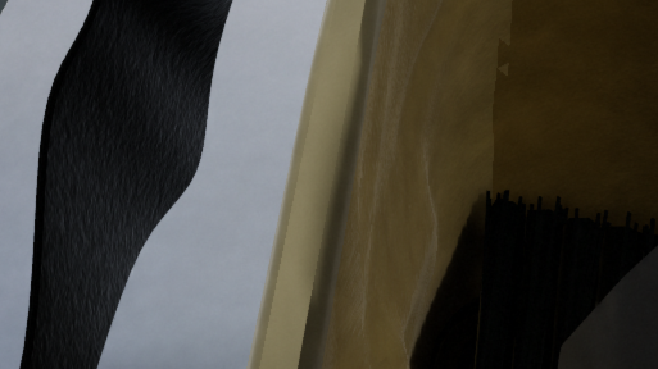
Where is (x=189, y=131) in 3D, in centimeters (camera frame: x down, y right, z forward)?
(-0.9, -2.4, 22.2)

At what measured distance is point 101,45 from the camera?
7.33 inches

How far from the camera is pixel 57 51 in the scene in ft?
1.44

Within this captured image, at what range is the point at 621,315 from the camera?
0.07 meters

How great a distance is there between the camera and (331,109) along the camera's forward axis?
0.11 meters

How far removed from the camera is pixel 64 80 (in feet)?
0.58

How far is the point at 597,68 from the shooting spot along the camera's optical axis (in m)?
0.23

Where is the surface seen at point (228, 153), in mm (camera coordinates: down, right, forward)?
(-9, -30, 390)

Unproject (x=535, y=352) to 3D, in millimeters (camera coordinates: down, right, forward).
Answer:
(28, 35, 220)

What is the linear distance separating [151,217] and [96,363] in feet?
0.11

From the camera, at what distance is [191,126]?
22.2cm

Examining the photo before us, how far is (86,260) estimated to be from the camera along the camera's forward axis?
0.19m

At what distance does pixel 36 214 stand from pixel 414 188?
2.26 inches

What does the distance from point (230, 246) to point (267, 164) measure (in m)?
0.03

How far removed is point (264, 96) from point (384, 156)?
23.6 cm

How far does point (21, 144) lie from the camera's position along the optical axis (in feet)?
1.33

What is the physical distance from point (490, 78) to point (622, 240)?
1.42 inches
